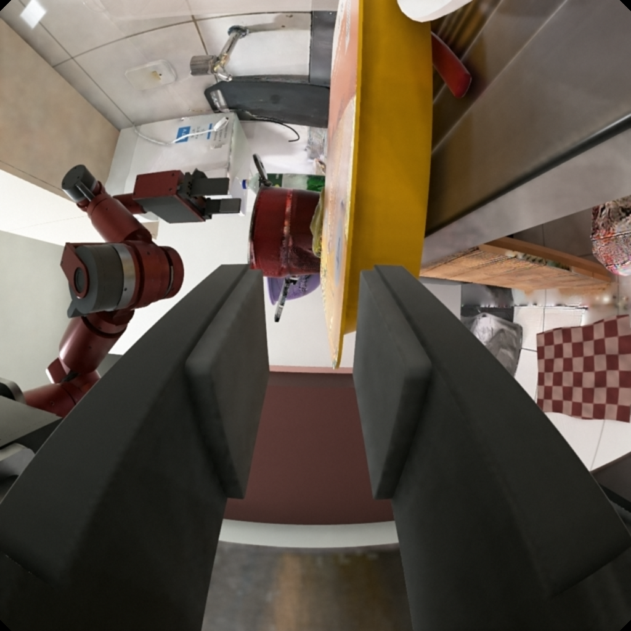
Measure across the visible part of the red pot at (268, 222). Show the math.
Physical size ≈ 6.8 cm
Edges: (251, 215), (290, 216)
Size in the image = sqrt((290 - 251)^2 + (216 - 215)^2) = 39 px
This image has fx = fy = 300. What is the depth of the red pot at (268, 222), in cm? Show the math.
Depth = focal length * physical size / size in the image = 300 * 6.8 / 39 = 52.3 cm
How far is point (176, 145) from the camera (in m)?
0.665
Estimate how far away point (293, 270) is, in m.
0.564
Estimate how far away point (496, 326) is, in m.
1.327
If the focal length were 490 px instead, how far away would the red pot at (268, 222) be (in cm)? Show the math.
Depth = focal length * physical size / size in the image = 490 * 6.8 / 39 = 85.4 cm
